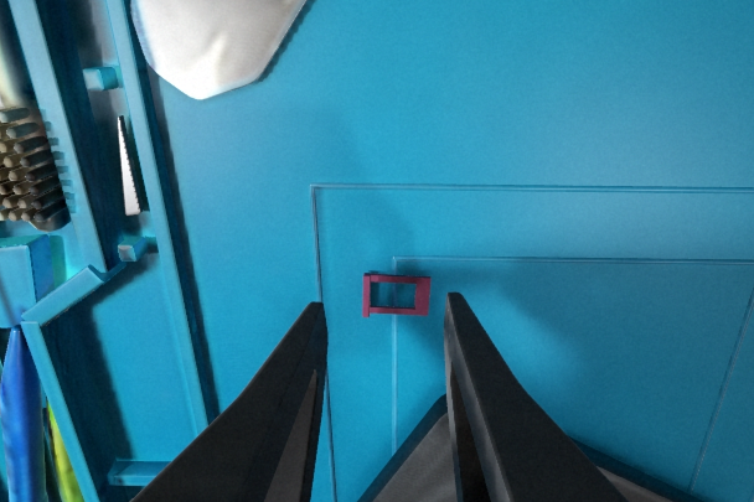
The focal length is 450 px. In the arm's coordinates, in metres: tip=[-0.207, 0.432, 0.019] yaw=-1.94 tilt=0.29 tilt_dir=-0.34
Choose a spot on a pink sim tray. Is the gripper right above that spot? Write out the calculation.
Pink sim tray: pixel (422, 280)
Spot straight below the gripper: (387, 278)
Error right in the image ≈ 0.010 m
Error up in the image ≈ 0.000 m
Image right, in the arm's axes = (cos(yaw), sin(yaw)) = (cos(-1.94), sin(-1.94)) = (-0.361, -0.933)
Image up, in the arm's axes = (-sin(yaw), cos(yaw)) = (0.933, -0.361)
Move = error right × image right + error up × image up = 0.010 × (-0.361, -0.933) + 0.000 × (0.933, -0.361) = (-0.004, -0.009) m
Goal = tip + move = (-0.207, 0.432) + (-0.004, -0.009) = (-0.211, 0.423) m
Length of the move = √((-0.004)² + (-0.009)²) = 0.010 m
Lined up (within 0.02 m)? 0.010 < 0.02, so yes
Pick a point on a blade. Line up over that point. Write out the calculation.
Blade: pixel (130, 179)
Spot straight below the gripper: (387, 278)
Error right in the image ≈ -0.064 m
Error up in the image ≈ 0.029 m
Image right, in the arm's axes = (cos(yaw), sin(yaw)) = (cos(-1.94), sin(-1.94)) = (-0.361, -0.933)
Image up, in the arm's axes = (-sin(yaw), cos(yaw)) = (0.933, -0.361)
Move = error right × image right + error up × image up = -0.064 × (-0.361, -0.933) + 0.029 × (0.933, -0.361) = (0.050, 0.049) m
Goal = tip + move = (-0.207, 0.432) + (0.050, 0.049) = (-0.157, 0.481) m
Length of the move = √(0.050² + 0.049²) = 0.070 m
Already lined up (within 0.02 m)? 0.070 ≥ 0.02, so no
